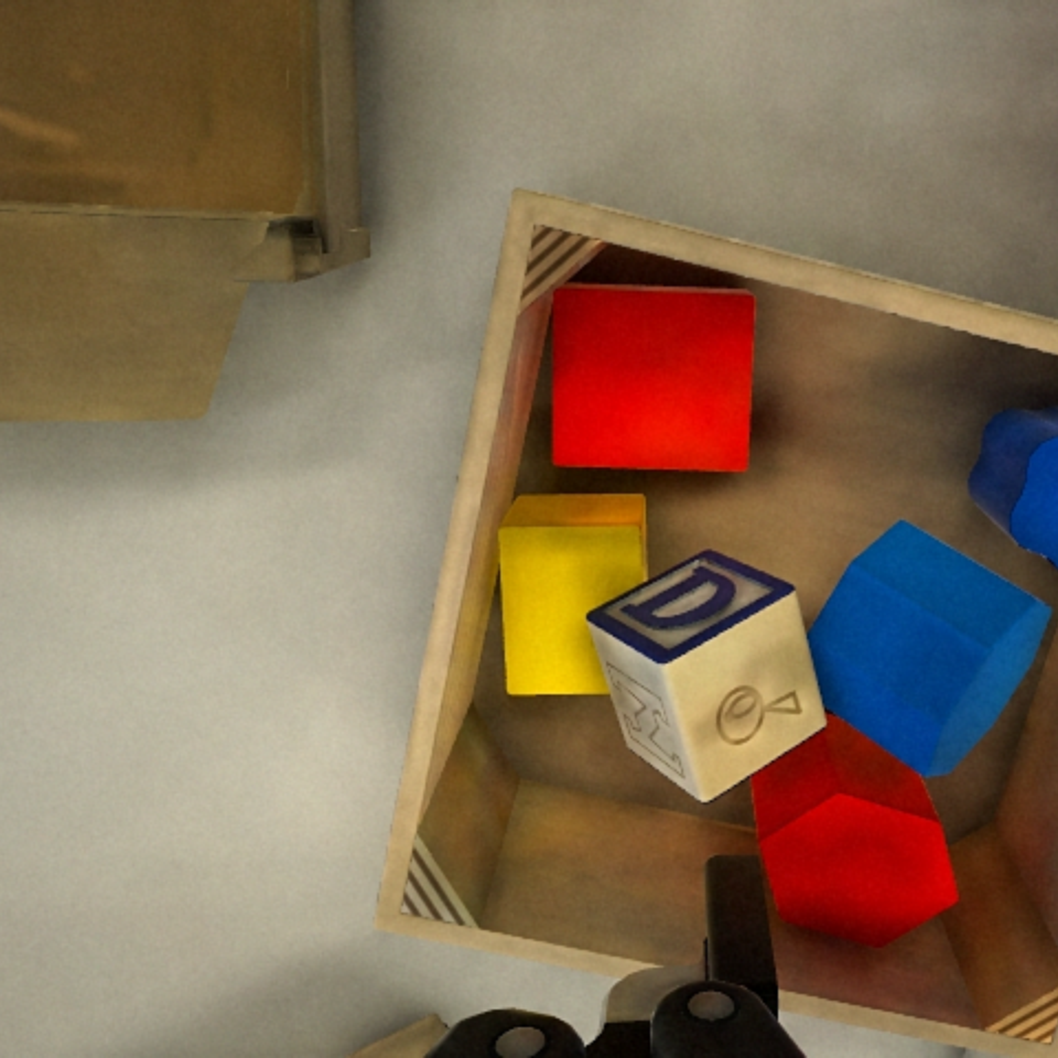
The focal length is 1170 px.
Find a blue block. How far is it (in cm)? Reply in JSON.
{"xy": [955, 662], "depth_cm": 19.8}
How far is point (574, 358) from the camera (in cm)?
22.3
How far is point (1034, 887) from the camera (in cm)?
24.0
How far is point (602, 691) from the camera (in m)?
0.231
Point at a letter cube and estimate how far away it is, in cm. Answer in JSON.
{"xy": [726, 622], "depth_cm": 20.0}
